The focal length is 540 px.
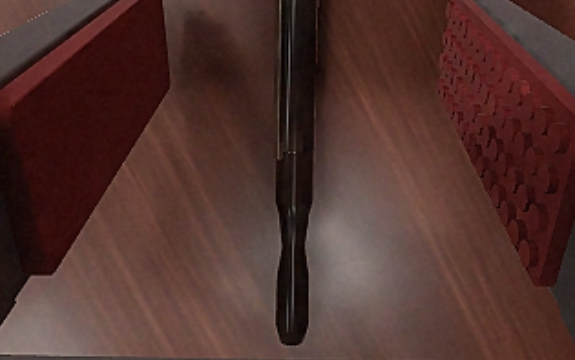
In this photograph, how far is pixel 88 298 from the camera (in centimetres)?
13.8

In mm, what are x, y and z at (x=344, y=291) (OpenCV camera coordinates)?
(14, 26, 135)

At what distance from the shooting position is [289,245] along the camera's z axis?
12.5cm

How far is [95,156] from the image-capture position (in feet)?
0.244

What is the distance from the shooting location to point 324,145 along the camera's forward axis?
127 millimetres

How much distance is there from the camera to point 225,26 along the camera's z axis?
122 millimetres

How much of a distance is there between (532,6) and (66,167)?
0.104 metres

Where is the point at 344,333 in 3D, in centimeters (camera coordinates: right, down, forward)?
(1.4, 3.6, 13.7)

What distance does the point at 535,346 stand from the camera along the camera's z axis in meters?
0.136

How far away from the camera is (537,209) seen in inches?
2.32

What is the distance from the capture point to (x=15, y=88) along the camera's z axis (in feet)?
0.186

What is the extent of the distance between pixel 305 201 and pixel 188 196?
2.9 cm

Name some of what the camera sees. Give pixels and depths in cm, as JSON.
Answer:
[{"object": "black pen", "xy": [292, 86], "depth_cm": 11.5}]
